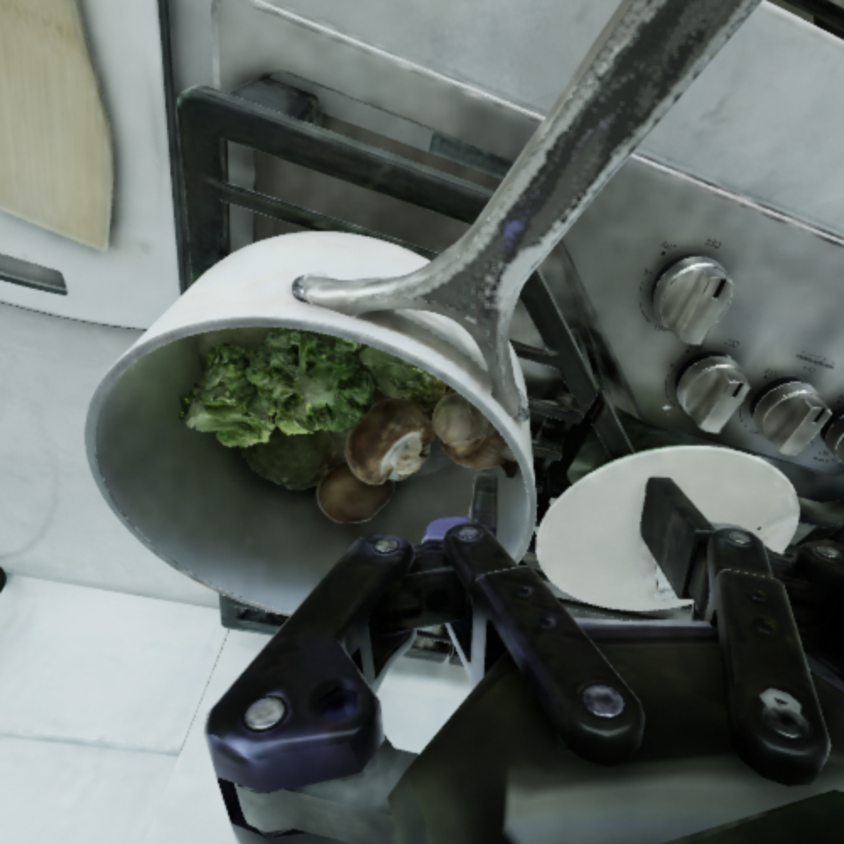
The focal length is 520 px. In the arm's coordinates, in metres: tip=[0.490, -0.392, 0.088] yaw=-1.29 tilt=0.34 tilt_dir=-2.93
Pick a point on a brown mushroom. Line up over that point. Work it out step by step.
Brown mushroom: pixel (382, 458)
Where the gripper would land: (542, 288)
Offset right in the picture ≈ -0.085 m
Offset up in the picture ≈ -0.075 m
Picture right, in the arm's axes = (cos(yaw), sin(yaw)) = (cos(-1.29), sin(-1.29)) = (0.277, -0.961)
Picture up, in the arm's axes = (-sin(yaw), cos(yaw)) = (0.961, 0.277)
Move = offset right × picture right + offset up × picture up = -0.085 × (0.277, -0.961) + (-0.075) × (0.961, 0.277) = (-0.096, 0.061) m
Target = tip + move = (0.490, -0.392) + (-0.096, 0.061) = (0.394, -0.331) m
Length of the move = √((-0.096)² + 0.061²) = 0.114 m
Already lined up (within 0.02 m)? 0.114 ≥ 0.02, so no
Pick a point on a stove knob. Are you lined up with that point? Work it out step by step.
Stove knob: pixel (713, 384)
Where the gripper would land: (542, 288)
Offset right in the picture ≈ 0.116 m
Offset up in the picture ≈ -0.059 m
Picture right, in the arm's axes = (cos(yaw), sin(yaw)) = (cos(-1.29), sin(-1.29)) = (0.277, -0.961)
Picture up, in the arm's axes = (-sin(yaw), cos(yaw)) = (0.961, 0.277)
Move = offset right × picture right + offset up × picture up = 0.116 × (0.277, -0.961) + (-0.059) × (0.961, 0.277) = (-0.025, -0.128) m
Target = tip + move = (0.490, -0.392) + (-0.025, -0.128) = (0.465, -0.520) m
Length of the move = √((-0.025)² + (-0.128)²) = 0.130 m
Lined up (within 0.02 m)? 0.130 ≥ 0.02, so no
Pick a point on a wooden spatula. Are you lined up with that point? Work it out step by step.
Wooden spatula: pixel (43, 41)
Where the gripper would land: (542, 288)
Offset right in the picture ≈ -0.234 m
Offset up in the picture ≈ 0.090 m
Picture right, in the arm's axes = (cos(yaw), sin(yaw)) = (cos(-1.29), sin(-1.29)) = (0.277, -0.961)
Picture up, in the arm's axes = (-sin(yaw), cos(yaw)) = (0.961, 0.277)
Move = offset right × picture right + offset up × picture up = -0.234 × (0.277, -0.961) + 0.090 × (0.961, 0.277) = (0.022, 0.250) m
Target = tip + move = (0.490, -0.392) + (0.022, 0.250) = (0.512, -0.142) m
Length of the move = √(0.022² + 0.250²) = 0.251 m
Lined up (within 0.02 m)? 0.251 ≥ 0.02, so no
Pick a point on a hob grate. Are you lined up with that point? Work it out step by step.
Hob grate: pixel (265, 115)
Where the gripper would land: (542, 288)
Offset right in the picture ≈ -0.130 m
Offset up in the picture ≈ 0.072 m
Picture right, in the arm's axes = (cos(yaw), sin(yaw)) = (cos(-1.29), sin(-1.29)) = (0.277, -0.961)
Picture up, in the arm's axes = (-sin(yaw), cos(yaw)) = (0.961, 0.277)
Move = offset right × picture right + offset up × picture up = -0.130 × (0.277, -0.961) + 0.072 × (0.961, 0.277) = (0.033, 0.145) m
Target = tip + move = (0.490, -0.392) + (0.033, 0.145) = (0.523, -0.247) m
Length of the move = √(0.033² + 0.145²) = 0.149 m
Lined up (within 0.02 m)? 0.149 ≥ 0.02, so no
